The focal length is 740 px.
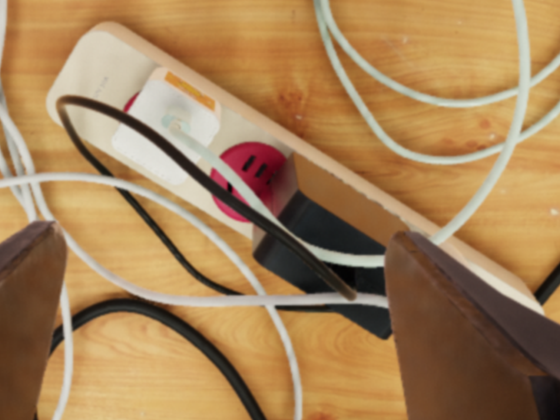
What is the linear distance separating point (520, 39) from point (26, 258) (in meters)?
0.19

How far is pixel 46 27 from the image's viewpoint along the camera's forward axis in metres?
0.32

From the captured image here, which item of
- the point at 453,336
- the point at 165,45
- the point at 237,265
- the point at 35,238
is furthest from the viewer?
the point at 237,265

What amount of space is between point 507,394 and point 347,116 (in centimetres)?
26.0

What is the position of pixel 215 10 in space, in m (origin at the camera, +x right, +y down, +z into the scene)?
(-0.029, -0.089, 0.325)

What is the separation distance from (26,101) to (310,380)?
0.657 ft

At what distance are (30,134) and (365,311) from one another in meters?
0.18

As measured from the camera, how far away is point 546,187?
0.36m

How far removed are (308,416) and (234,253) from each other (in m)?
0.11

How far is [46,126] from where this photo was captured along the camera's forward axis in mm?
340

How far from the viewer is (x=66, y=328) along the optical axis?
353mm

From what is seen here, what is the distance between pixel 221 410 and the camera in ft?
1.30

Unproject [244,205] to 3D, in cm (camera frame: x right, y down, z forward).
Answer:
(-1.0, -0.1, 21.1)

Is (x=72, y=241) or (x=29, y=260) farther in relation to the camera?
(x=72, y=241)

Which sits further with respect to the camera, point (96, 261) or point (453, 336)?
point (96, 261)

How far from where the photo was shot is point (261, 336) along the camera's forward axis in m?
0.38

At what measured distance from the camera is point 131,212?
0.36 metres

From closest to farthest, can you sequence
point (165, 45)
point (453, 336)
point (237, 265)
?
point (453, 336)
point (165, 45)
point (237, 265)

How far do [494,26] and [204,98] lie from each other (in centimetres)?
14.0

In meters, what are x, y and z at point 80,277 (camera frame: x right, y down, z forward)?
(-0.099, 0.033, 0.367)

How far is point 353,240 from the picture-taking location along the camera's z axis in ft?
0.86

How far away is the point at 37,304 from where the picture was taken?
0.13 metres

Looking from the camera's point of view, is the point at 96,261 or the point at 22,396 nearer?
the point at 22,396
